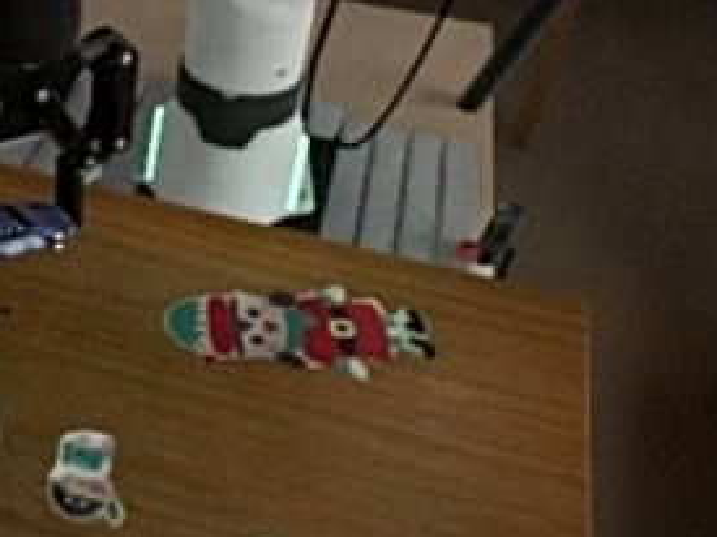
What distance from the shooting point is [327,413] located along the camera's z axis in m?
0.589

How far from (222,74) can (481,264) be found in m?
0.330

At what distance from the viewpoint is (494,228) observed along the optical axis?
101.4 centimetres

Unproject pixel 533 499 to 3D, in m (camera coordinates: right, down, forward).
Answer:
(0.090, 0.123, 0.571)

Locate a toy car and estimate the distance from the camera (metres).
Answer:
(22, 225), 0.518 metres

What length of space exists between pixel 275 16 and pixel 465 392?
41.7 centimetres

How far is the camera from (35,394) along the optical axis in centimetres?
54.8

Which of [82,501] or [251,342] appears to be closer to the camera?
[82,501]

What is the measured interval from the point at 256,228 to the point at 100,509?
279 mm

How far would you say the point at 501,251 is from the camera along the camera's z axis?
105.0 cm

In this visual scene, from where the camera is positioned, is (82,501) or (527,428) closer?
(82,501)

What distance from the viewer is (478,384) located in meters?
0.638

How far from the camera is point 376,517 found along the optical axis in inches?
21.06

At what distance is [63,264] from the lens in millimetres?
647

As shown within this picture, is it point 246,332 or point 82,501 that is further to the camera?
point 246,332

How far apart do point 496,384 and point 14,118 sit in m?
0.326

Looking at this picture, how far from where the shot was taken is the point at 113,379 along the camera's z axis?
57.2 centimetres

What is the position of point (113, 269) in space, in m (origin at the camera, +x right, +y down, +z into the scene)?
(-0.157, 0.000, 0.653)
